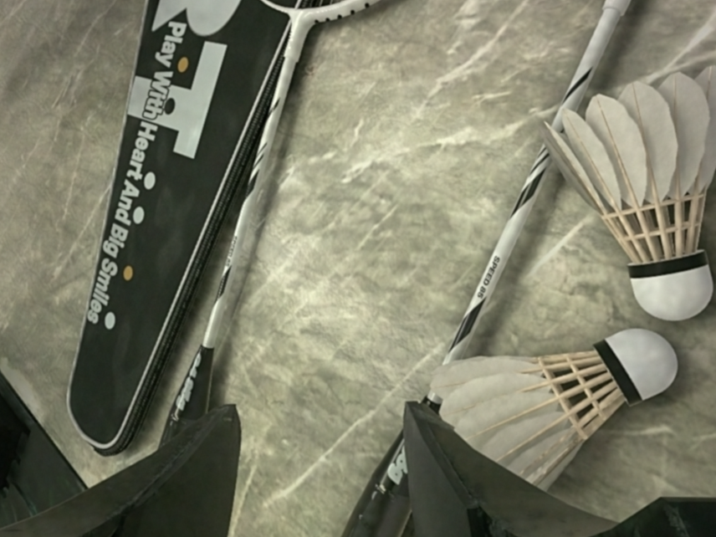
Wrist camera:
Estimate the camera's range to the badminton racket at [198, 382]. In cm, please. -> 35.7 centimeters
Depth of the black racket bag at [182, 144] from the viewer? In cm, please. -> 38.9 centimeters
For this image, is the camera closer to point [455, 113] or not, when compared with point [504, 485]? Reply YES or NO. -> NO
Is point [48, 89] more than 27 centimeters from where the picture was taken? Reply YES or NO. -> YES
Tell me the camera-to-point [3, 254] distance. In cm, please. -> 55.0 centimeters
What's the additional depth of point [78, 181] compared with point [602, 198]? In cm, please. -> 24.7 centimeters
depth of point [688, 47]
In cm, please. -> 24.1 centimeters
